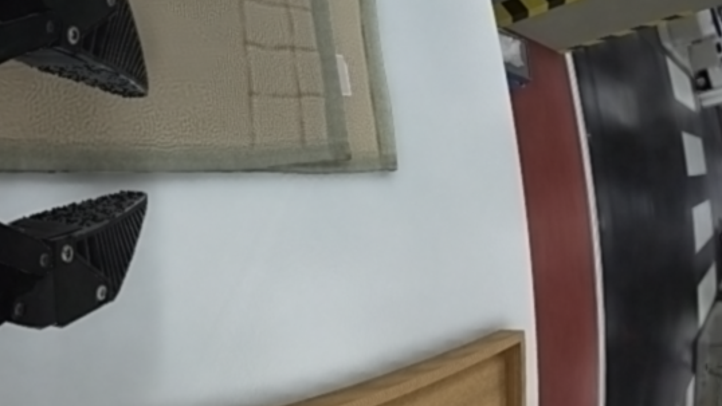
how far should the hand go to the side and up or down to be in front of the wooden tray at [384, 389]
(a) 10 centimeters to the left and 15 centimeters down
(b) 10 centimeters to the right and 15 centimeters down
(c) 10 centimeters to the left and 15 centimeters up
(d) 10 centimeters to the right and 15 centimeters up
(b) 10 centimeters to the right and 15 centimeters down

What is the Euclidean distance from the gripper fingertips to point [459, 287]?
(a) 59 centimeters
(b) 14 centimeters
(c) 29 centimeters
(d) 7 centimeters
(c) 29 centimeters

Going 4 centimeters along the direction the fingers point: short of the wooden tray at [384, 389] still?
(a) No
(b) Yes
(b) Yes

